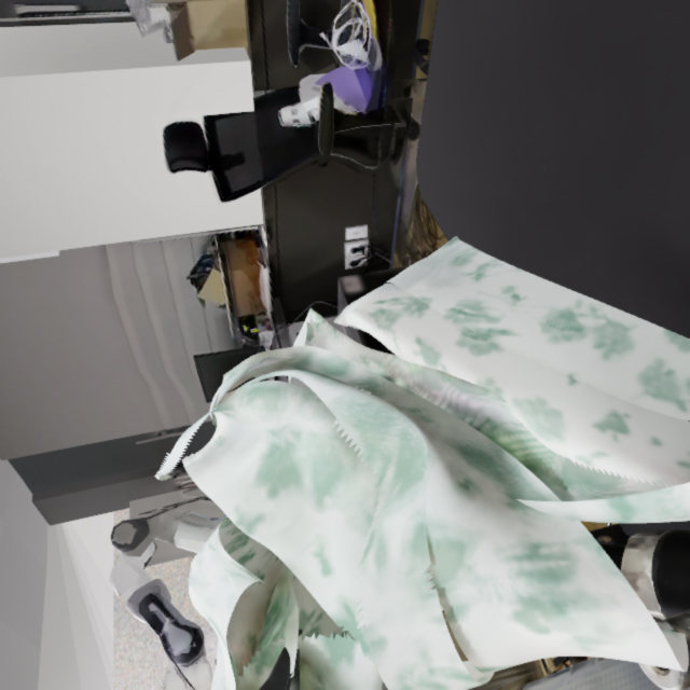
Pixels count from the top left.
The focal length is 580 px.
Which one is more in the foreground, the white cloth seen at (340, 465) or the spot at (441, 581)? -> Looks like the spot at (441, 581).
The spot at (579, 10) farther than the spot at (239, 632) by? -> By about 23.7 cm.
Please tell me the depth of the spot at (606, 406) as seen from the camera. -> Roughly 16.6 cm.
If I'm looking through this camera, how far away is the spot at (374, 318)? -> Looks like 20.1 cm.
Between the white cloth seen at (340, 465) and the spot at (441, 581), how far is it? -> They're about 4.2 cm apart.
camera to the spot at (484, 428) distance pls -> About 16.7 cm from the camera.
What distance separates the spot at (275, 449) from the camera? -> 16.0 cm, roughly.
